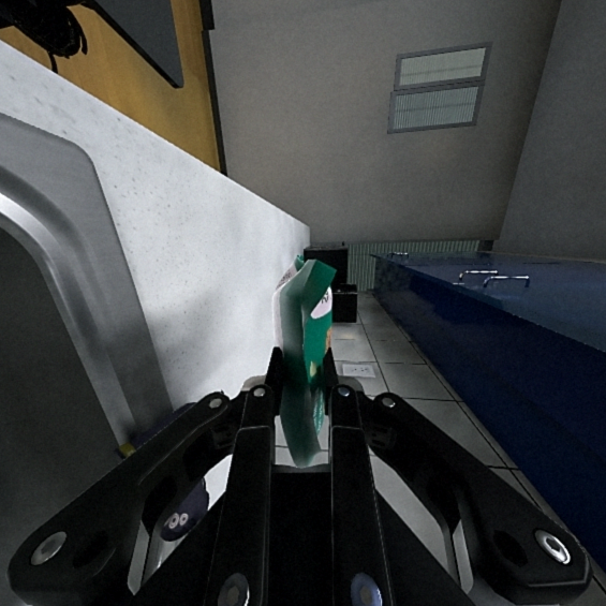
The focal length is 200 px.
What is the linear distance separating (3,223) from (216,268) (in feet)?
0.74

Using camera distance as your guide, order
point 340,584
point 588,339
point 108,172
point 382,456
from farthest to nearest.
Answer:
point 588,339 → point 108,172 → point 382,456 → point 340,584

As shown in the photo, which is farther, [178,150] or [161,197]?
[178,150]

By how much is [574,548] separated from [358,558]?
0.05m

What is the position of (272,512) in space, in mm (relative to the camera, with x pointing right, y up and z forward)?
(-8, -57, 53)

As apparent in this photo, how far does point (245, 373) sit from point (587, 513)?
25.78 inches

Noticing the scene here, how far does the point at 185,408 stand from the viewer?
9.80 inches

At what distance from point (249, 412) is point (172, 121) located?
2.00 metres

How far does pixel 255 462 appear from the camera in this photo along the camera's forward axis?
0.06 metres

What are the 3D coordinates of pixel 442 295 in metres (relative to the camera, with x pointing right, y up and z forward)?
(0.532, 0.025, 0.766)

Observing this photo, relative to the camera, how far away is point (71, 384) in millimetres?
173

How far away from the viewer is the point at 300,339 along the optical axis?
0.10 meters

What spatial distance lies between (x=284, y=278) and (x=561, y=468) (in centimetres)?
62.3

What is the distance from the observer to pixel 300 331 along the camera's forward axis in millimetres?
97

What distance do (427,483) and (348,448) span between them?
0.115 feet

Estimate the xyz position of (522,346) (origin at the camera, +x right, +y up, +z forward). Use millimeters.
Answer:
(491, -100, 445)

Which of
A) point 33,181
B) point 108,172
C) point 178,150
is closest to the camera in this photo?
point 33,181

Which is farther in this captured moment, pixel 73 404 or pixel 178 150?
pixel 178 150

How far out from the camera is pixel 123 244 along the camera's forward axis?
0.19 m

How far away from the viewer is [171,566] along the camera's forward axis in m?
0.04

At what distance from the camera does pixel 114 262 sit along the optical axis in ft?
0.58

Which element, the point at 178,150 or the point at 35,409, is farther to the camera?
the point at 178,150

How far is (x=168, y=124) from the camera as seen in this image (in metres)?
1.36
